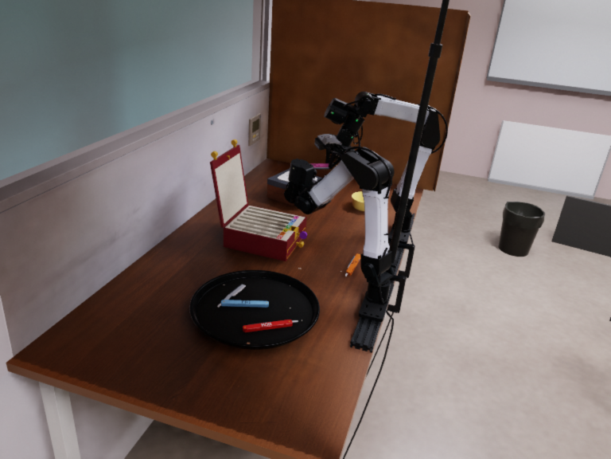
### Is distance camera to the mon razor seen at x=265, y=326 smaller than 2.2 feet?
(a) No
(b) Yes
a

### So which is further, the black tray seen at x=304, y=300 or the case seen at x=282, y=228?
(a) the case
(b) the black tray
a

### Seen from the camera, which is farther off, pixel x=324, y=154 or the fri razor seen at x=235, y=303?
(a) pixel x=324, y=154
(b) the fri razor seen at x=235, y=303
a

### does the camera sit more than 10 feet from pixel x=217, y=189
(a) Yes
(b) No
b

